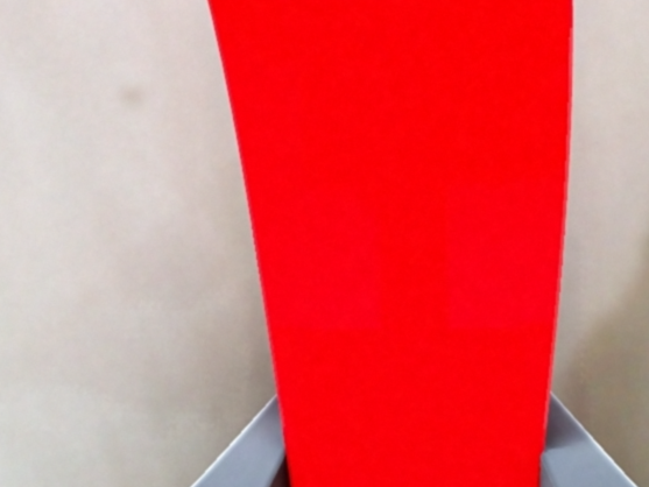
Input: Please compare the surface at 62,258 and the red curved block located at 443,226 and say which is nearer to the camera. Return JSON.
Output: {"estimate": "red curved block located at 443,226"}
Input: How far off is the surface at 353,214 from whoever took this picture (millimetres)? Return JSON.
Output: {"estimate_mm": 86}
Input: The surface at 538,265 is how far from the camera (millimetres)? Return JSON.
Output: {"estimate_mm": 85}
